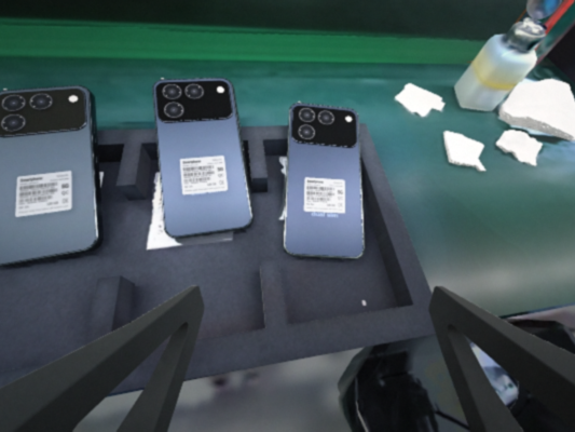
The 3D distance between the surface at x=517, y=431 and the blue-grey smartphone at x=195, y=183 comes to 24.5 cm.
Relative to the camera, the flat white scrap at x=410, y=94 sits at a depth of 37.0 cm.
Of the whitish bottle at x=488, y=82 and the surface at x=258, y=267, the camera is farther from the whitish bottle at x=488, y=82.
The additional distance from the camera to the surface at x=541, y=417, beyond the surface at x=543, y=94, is 8.1 cm.
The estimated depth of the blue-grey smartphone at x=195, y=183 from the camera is 24.0 cm.
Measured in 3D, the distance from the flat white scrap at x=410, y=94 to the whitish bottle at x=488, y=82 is 9.7 cm.
